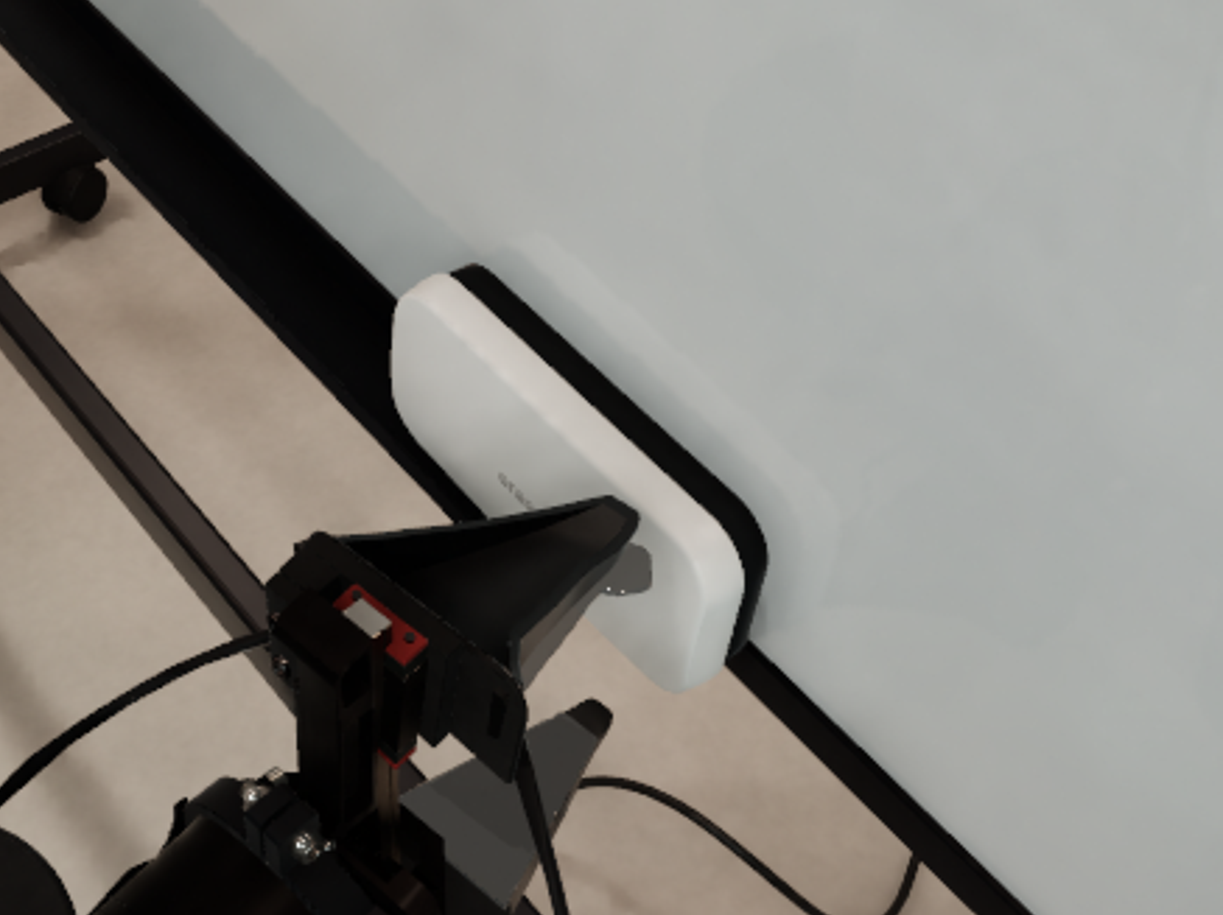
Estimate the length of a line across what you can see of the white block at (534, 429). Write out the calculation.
Actual size: about 13.2 cm
Opposite edges: (401, 296), (747, 642)
Apparent size = sqrt((747 - 401)^2 + (642 - 296)^2) = 489 px
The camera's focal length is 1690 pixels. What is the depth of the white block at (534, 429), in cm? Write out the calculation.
Distance from the camera = focal length * actual size / apparent size = 1690 * 13.2 / 489 = 45.6 cm
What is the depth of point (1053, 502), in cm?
32.1
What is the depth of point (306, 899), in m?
0.34
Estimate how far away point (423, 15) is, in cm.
43.7
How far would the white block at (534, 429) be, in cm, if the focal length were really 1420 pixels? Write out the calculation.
Distance from the camera = focal length * actual size / apparent size = 1420 * 13.2 / 489 = 38.3 cm
